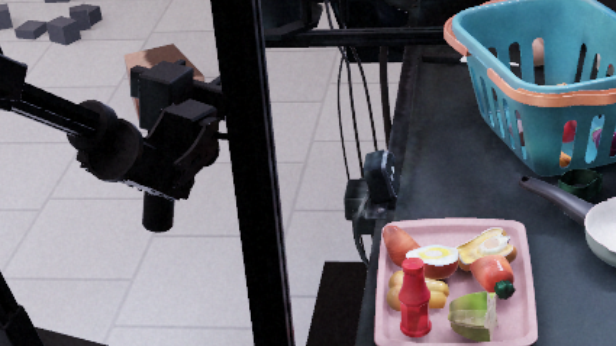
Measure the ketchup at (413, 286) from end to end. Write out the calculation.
Physical size: about 7.7 cm
Edge pixels: (412, 257), (416, 337)
Size in pixels = sqrt((416 - 412)^2 + (337 - 257)^2) = 80 px
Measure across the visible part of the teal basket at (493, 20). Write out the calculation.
Physical size: about 19.5 cm
Edge pixels: (494, 130), (613, 11)
Size in pixels = sqrt((613 - 494)^2 + (130 - 11)^2) = 168 px
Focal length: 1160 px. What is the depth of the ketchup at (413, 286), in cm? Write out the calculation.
Depth = focal length * physical size / size in pixels = 1160 * 7.7 / 80 = 111.7 cm
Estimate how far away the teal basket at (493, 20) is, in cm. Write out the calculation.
Depth = focal length * physical size / size in pixels = 1160 * 19.5 / 168 = 134.6 cm
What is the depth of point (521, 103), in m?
1.25
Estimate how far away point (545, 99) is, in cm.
119.5
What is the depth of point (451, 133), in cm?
140.6
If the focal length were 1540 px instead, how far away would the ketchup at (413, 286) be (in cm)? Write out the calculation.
Depth = focal length * physical size / size in pixels = 1540 * 7.7 / 80 = 148.2 cm
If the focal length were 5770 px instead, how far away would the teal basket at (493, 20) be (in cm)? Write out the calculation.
Depth = focal length * physical size / size in pixels = 5770 * 19.5 / 168 = 669.7 cm
